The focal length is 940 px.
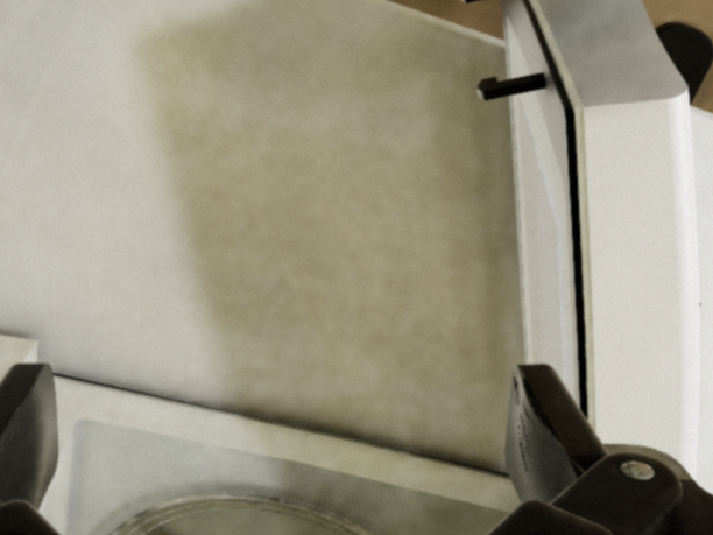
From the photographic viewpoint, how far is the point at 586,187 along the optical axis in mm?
320

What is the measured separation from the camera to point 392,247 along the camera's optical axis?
67.6 cm

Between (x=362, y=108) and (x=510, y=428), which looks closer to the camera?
(x=510, y=428)

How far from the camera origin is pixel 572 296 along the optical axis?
35.5cm

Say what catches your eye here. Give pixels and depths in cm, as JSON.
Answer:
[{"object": "white microwave", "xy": [587, 252], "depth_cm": 33.2}]

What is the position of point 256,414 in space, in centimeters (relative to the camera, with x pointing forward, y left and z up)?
(75.9, 8.1, -12.0)

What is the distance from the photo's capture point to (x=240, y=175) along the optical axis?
65.3 cm

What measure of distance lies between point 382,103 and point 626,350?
31.9 centimetres

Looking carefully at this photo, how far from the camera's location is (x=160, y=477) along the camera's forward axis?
0.726 m

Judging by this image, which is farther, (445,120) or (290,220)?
(290,220)

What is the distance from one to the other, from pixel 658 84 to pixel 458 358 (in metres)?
0.431

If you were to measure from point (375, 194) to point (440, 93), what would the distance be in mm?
83

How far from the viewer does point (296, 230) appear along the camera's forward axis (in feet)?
2.206

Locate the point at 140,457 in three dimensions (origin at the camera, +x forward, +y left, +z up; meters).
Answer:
(0.716, 0.168, -0.148)

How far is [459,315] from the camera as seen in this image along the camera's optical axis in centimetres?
70.2

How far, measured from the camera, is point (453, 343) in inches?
28.13

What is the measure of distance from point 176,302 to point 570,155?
0.446 metres

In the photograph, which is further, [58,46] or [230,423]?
[230,423]
